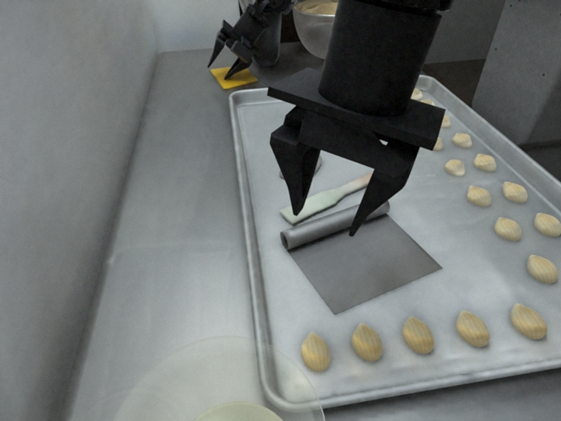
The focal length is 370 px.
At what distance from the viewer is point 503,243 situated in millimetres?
468

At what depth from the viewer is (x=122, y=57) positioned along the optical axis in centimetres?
73.1

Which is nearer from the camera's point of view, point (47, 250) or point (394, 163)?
point (394, 163)

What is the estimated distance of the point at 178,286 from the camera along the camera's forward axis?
43.3cm

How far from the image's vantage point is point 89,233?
493 mm

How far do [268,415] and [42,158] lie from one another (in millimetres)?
351

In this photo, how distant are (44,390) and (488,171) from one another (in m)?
0.65

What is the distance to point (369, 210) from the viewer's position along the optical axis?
0.812 feet

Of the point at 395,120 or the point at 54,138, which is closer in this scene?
the point at 395,120

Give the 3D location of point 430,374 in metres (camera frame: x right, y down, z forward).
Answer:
(0.141, 0.154, 0.345)

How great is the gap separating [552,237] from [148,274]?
1.685 feet

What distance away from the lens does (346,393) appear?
0.33m

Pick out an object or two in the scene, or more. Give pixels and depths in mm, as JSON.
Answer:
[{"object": "metal bench scraper", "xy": [377, 241], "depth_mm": 474}, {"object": "dough mound", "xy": [480, 200], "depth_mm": 518}]

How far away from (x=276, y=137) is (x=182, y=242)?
0.973 feet

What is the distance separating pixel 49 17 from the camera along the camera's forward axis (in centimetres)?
45.0

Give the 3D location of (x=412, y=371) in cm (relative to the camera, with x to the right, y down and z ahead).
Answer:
(12.5, 15.3, 34.8)

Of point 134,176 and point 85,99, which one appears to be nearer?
point 85,99

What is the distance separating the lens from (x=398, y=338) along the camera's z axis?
14.71 inches
